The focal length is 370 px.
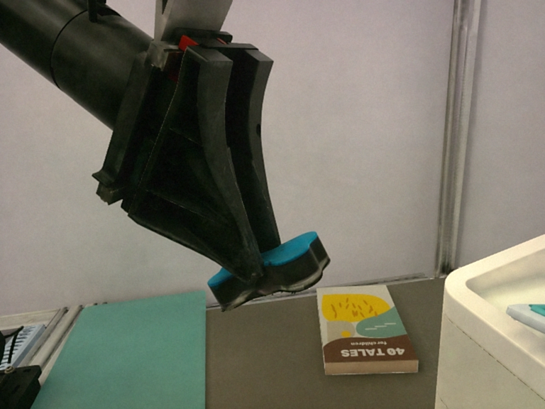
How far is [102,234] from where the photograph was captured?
71.8 cm

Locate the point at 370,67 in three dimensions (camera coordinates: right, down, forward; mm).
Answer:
(176, -245, 663)

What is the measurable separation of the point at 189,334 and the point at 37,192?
1.264 ft

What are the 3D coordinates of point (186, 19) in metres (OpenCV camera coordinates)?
(-0.040, -0.085, 0.170)

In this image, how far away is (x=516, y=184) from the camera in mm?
590

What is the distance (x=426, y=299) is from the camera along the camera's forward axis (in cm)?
66.6

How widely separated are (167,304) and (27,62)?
0.579 m

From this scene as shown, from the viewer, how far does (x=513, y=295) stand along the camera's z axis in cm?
26.8

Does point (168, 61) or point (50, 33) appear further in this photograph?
point (50, 33)

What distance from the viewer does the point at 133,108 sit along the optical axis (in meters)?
0.175

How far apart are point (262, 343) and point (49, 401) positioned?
0.309 meters

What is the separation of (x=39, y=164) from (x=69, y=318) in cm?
29.9

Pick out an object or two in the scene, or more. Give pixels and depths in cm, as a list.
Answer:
- blue bone-shaped whiteboard eraser (309,260): 19.6 cm

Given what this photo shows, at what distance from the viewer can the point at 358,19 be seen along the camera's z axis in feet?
2.084

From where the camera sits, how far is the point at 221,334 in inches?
24.52

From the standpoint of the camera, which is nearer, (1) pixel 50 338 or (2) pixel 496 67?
(2) pixel 496 67

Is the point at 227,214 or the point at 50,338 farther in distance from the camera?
the point at 50,338

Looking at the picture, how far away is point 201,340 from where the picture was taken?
0.609 metres
